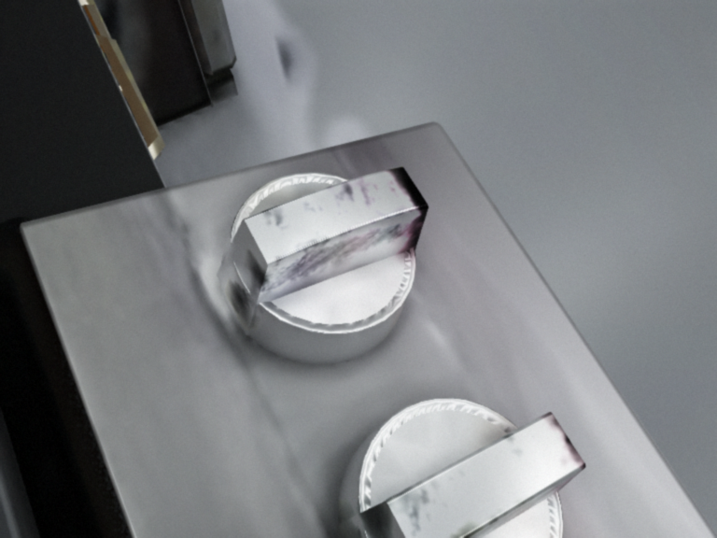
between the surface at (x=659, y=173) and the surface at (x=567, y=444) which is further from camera The surface at (x=659, y=173)
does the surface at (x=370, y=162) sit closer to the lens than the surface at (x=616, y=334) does Yes
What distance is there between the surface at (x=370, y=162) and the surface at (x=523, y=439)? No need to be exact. 0.11 meters
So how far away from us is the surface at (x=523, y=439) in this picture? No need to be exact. 0.15 meters
